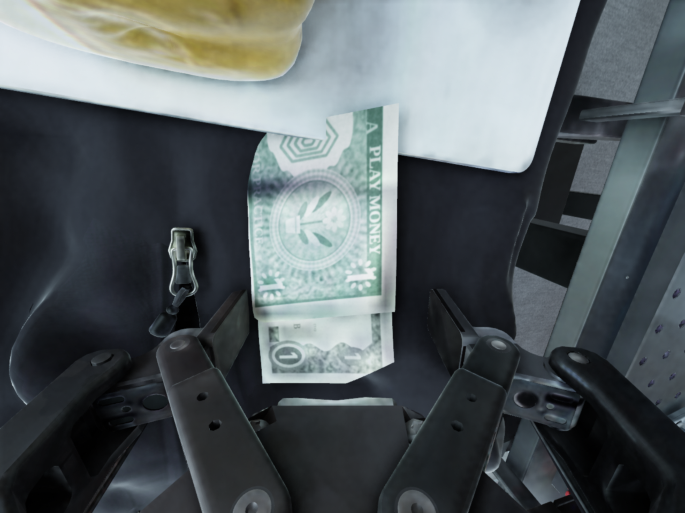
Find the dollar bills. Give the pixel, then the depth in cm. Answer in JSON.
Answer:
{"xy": [294, 239], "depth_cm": 11.6}

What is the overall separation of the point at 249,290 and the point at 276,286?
0.01 metres

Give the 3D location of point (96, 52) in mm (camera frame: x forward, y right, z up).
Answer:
(70, -62, 52)

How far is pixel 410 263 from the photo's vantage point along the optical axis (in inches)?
5.28

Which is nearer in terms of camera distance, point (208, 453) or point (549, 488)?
point (208, 453)

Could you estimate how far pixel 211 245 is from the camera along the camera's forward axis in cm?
11.3

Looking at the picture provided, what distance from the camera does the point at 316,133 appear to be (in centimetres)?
10.1

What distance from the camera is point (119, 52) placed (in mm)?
69

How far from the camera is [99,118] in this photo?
0.09 meters

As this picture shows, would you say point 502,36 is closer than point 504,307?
Yes

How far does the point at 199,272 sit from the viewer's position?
0.12m

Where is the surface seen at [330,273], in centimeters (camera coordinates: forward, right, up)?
(11.9, -0.5, -0.8)

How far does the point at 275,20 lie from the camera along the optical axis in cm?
5.5

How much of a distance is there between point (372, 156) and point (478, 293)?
0.305 ft

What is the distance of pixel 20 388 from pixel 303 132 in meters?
0.13

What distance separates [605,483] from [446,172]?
11.7 centimetres

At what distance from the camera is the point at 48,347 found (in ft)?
0.31

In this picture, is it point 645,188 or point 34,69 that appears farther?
point 645,188
